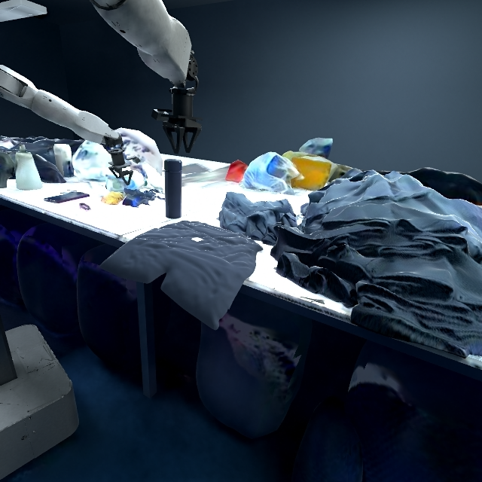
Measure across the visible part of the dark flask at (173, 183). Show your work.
True span ≈ 22.8 cm
Edge pixels: (173, 159), (173, 219)
Span in the image = 219 - 159 = 60 px
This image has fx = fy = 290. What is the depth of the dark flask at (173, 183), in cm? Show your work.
Distance = focal length × true span / span in the image = 290 × 22.8 / 60 = 110.2 cm
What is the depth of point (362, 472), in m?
0.797
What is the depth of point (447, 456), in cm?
66.2
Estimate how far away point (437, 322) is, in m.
0.558
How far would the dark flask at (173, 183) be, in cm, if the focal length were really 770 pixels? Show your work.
Distance = focal length × true span / span in the image = 770 × 22.8 / 60 = 292.6 cm
